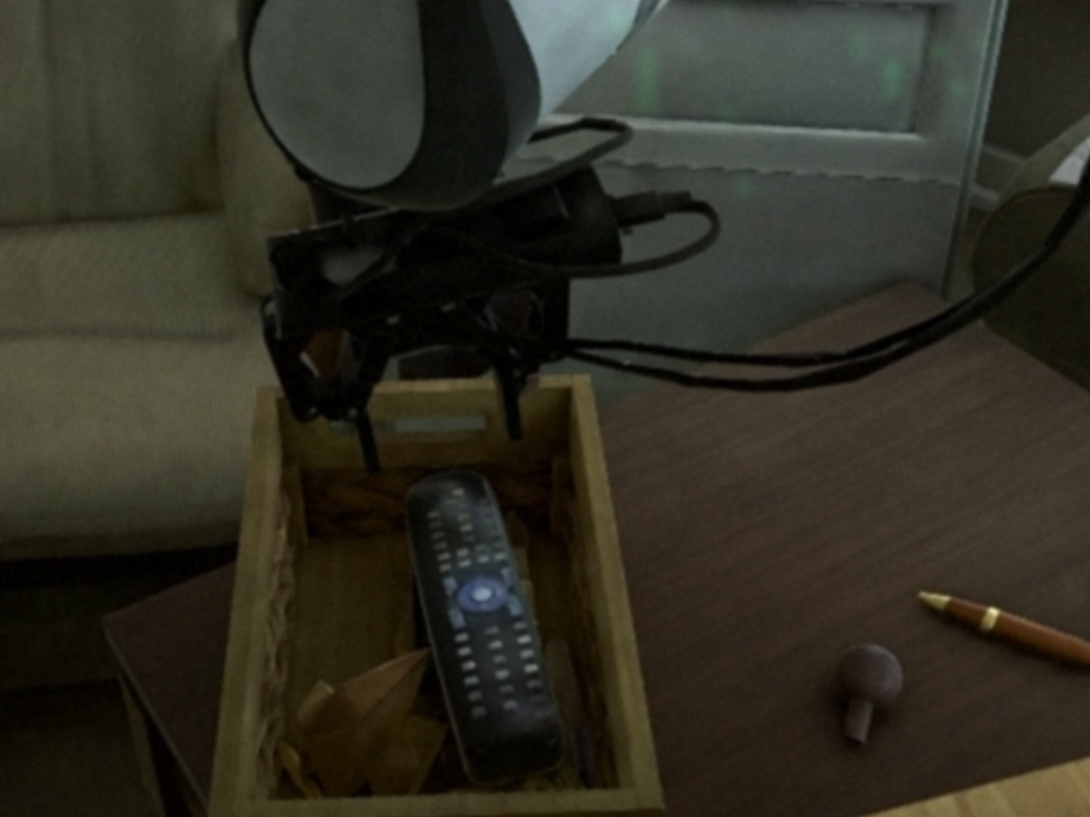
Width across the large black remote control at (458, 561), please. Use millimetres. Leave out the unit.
54
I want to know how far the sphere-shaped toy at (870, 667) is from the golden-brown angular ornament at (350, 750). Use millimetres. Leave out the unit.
286
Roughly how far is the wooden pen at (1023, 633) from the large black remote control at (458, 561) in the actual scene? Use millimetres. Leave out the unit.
329
